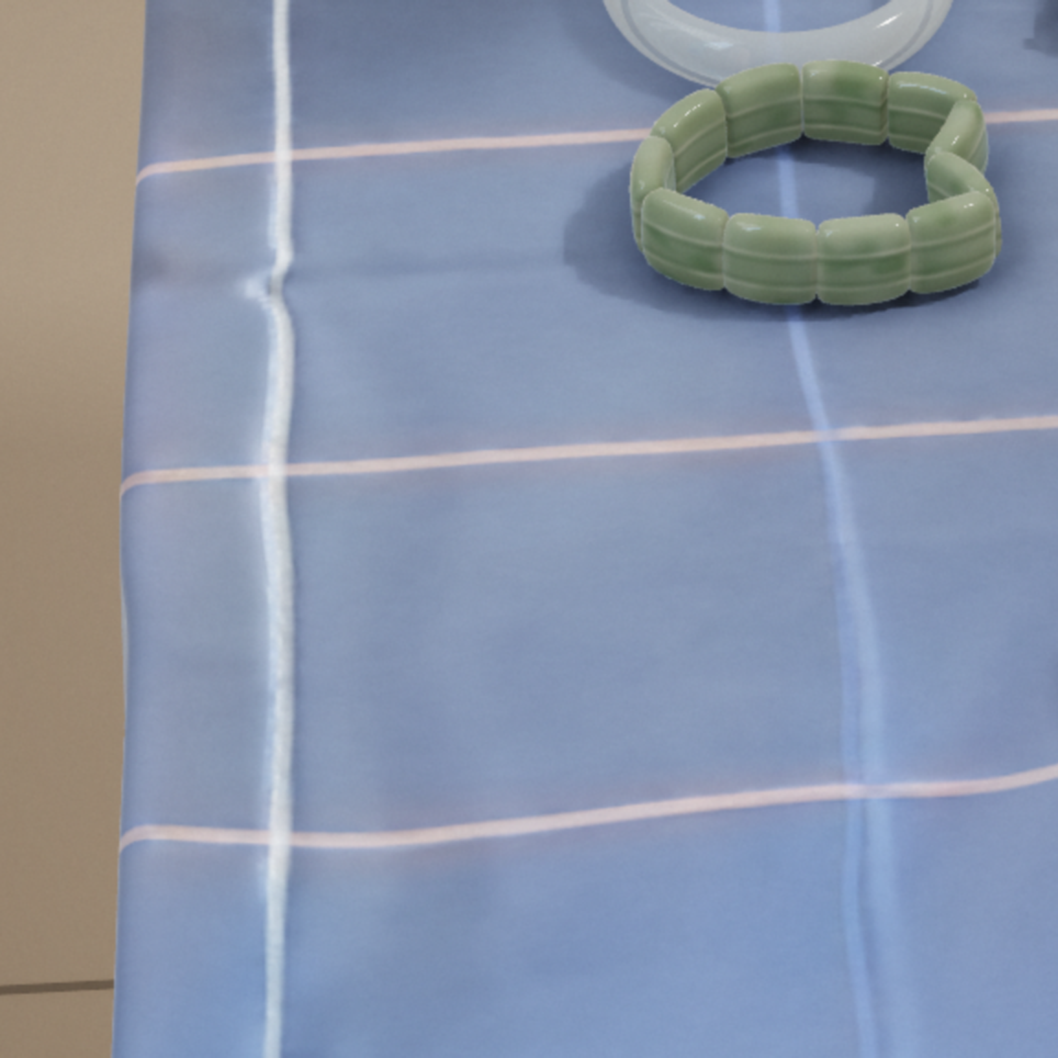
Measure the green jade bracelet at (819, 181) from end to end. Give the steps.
Actual size ≈ 7.0 cm
Opposite edges: (630, 181), (986, 181)
Size in pixels = 986 - 630 = 356 px
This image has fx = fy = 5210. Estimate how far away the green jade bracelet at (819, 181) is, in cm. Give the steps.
Distance = focal length * actual size / size in pixels = 5210 * 7.0 / 356 = 102.4 cm
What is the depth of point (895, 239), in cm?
101.8
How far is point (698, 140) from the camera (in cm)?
104.8
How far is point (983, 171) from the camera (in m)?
1.05
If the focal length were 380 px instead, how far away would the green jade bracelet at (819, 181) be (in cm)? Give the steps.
Distance = focal length * actual size / size in pixels = 380 * 7.0 / 356 = 7.5 cm
